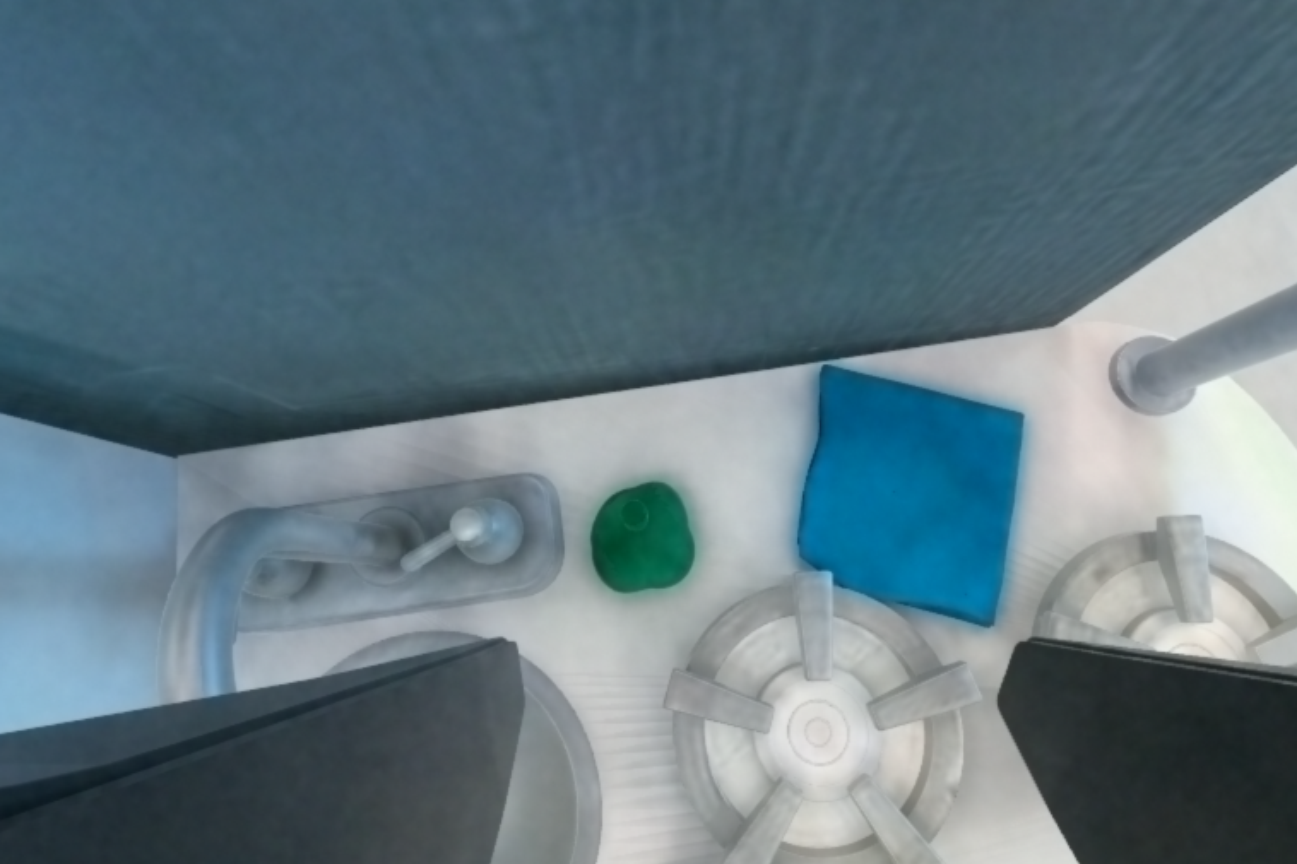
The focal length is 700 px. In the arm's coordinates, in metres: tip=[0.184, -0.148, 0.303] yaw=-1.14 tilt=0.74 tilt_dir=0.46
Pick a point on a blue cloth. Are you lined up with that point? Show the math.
Blue cloth: pixel (940, 546)
Spot straight below the gripper: (700, 602)
Gap right in the picture ≈ 0.114 m
Gap up in the picture ≈ 0.026 m
Picture right, in the arm's axes = (cos(yaw), sin(yaw)) = (cos(-1.14), sin(-1.14)) = (0.418, -0.909)
Picture up, in the arm's axes = (-sin(yaw), cos(yaw)) = (0.909, 0.418)
Move = gap right × picture right + gap up × picture up = 0.114 × (0.418, -0.909) + 0.026 × (0.909, 0.418) = (0.071, -0.093) m
Target = tip + move = (0.184, -0.148) + (0.071, -0.093) = (0.255, -0.241) m
Length of the move = √(0.071² + (-0.093)²) = 0.117 m
Lined up (within 0.02 m)? 0.117 ≥ 0.02, so no
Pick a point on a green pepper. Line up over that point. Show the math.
Green pepper: pixel (628, 541)
Spot straight below the gripper: (700, 602)
Gap right in the picture ≈ -0.032 m
Gap up in the picture ≈ 0.028 m
Picture right, in the arm's axes = (cos(yaw), sin(yaw)) = (cos(-1.14), sin(-1.14)) = (0.418, -0.909)
Picture up, in the arm's axes = (-sin(yaw), cos(yaw)) = (0.909, 0.418)
Move = gap right × picture right + gap up × picture up = -0.032 × (0.418, -0.909) + 0.028 × (0.909, 0.418) = (0.012, 0.041) m
Target = tip + move = (0.184, -0.148) + (0.012, 0.041) = (0.196, -0.107) m
Length of the move = √(0.012² + 0.041²) = 0.043 m
Lined up before the move (within 0.02 m)? 0.043 ≥ 0.02, so no
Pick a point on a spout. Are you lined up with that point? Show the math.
Spout: pixel (194, 630)
Spot straight below the gripper: (700, 602)
Gap right in the picture ≈ -0.137 m
Gap up in the picture ≈ -0.002 m
Picture right, in the arm's axes = (cos(yaw), sin(yaw)) = (cos(-1.14), sin(-1.14)) = (0.418, -0.909)
Picture up, in the arm's axes = (-sin(yaw), cos(yaw)) = (0.909, 0.418)
Move = gap right × picture right + gap up × picture up = -0.137 × (0.418, -0.909) + (-0.002) × (0.909, 0.418) = (-0.059, 0.124) m
Target = tip + move = (0.184, -0.148) + (-0.059, 0.124) = (0.125, -0.024) m
Length of the move = √((-0.059)² + 0.124²) = 0.137 m
Lined up (within 0.02 m)? 0.137 ≥ 0.02, so no
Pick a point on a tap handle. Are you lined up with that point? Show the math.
Tap handle: pixel (498, 524)
Spot straight below the gripper: (700, 602)
Gap right in the picture ≈ -0.088 m
Gap up in the picture ≈ 0.034 m
Picture right, in the arm's axes = (cos(yaw), sin(yaw)) = (cos(-1.14), sin(-1.14)) = (0.418, -0.909)
Picture up, in the arm's axes = (-sin(yaw), cos(yaw)) = (0.909, 0.418)
Move = gap right × picture right + gap up × picture up = -0.088 × (0.418, -0.909) + 0.034 × (0.909, 0.418) = (-0.006, 0.094) m
Target = tip + move = (0.184, -0.148) + (-0.006, 0.094) = (0.178, -0.054) m
Length of the move = √((-0.006)² + 0.094²) = 0.094 m
Lined up (within 0.02 m)? 0.094 ≥ 0.02, so no
